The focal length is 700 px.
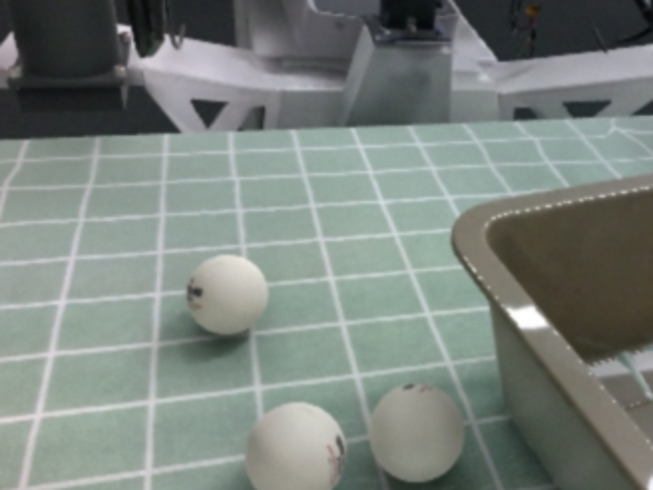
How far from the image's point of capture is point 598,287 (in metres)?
0.332

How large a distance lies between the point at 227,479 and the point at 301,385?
0.060 meters

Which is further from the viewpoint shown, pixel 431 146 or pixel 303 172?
pixel 431 146

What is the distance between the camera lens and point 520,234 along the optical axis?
0.304m

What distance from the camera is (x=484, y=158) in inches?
20.99

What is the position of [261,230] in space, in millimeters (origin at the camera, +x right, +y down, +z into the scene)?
(-40, -9, 447)

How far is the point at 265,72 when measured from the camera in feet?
2.584

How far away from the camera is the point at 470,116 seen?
79.8 centimetres

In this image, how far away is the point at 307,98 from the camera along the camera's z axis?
2.514 ft

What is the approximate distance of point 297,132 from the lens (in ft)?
1.834

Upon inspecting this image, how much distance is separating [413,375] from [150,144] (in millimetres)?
293

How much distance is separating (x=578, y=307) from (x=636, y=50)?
488 mm

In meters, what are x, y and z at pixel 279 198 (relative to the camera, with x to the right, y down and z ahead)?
(-0.030, -0.032, 0.479)

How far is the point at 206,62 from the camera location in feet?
2.297

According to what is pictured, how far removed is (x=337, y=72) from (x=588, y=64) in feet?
0.919

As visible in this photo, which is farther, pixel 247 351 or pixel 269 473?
pixel 247 351

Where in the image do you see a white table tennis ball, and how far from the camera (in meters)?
(223, 283), 0.344 meters

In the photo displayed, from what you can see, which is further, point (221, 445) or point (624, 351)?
point (624, 351)
